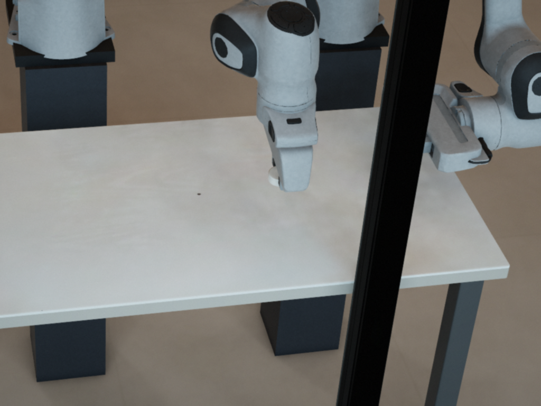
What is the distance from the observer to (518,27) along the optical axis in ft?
7.202

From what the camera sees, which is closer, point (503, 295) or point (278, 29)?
point (278, 29)

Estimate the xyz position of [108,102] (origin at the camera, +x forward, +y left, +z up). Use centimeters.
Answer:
(361.5, 43.0, 26.7)

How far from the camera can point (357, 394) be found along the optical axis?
6.767 ft

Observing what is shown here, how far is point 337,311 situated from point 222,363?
0.264 metres

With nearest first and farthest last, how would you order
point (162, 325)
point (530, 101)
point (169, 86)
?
point (530, 101) < point (162, 325) < point (169, 86)

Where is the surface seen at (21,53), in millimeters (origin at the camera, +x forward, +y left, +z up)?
(2325, 426, 256)

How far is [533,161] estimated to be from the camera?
3545mm

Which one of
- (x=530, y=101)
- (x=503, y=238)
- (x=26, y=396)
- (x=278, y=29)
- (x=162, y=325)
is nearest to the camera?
(x=278, y=29)

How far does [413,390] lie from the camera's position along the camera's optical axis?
2.834 metres

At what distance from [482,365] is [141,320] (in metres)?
0.738

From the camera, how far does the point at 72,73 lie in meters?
2.350

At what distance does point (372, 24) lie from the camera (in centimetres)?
247.4

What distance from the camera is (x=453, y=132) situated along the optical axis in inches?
84.02

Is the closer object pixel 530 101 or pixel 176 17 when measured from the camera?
pixel 530 101

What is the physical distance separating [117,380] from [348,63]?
830 mm

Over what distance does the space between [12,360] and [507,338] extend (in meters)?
1.068

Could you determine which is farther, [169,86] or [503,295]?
[169,86]

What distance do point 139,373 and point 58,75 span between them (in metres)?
0.743

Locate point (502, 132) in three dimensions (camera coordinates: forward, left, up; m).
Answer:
(2.159, -0.367, 0.112)

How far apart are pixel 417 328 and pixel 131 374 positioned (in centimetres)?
64.1

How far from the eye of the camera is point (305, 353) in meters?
2.897

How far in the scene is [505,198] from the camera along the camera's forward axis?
3.404m
